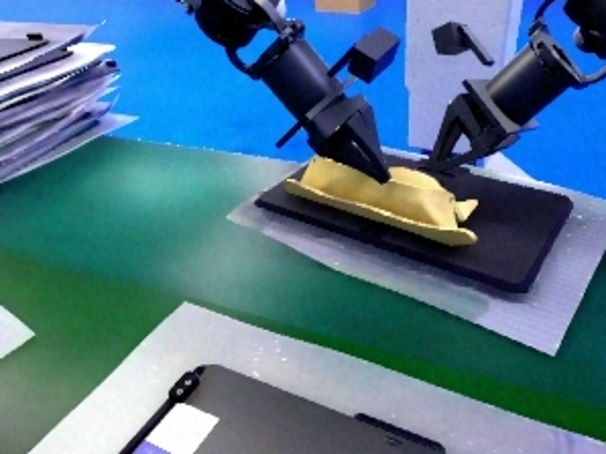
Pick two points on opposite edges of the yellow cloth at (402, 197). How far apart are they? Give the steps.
Physical size ≈ 19.8 cm
Endpoints: (308, 167), (465, 218)
Size in the image = √((465 − 308)² + (218 − 167)²) = 165 px
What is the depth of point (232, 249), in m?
0.558
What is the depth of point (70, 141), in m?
0.815
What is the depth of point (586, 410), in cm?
37.1
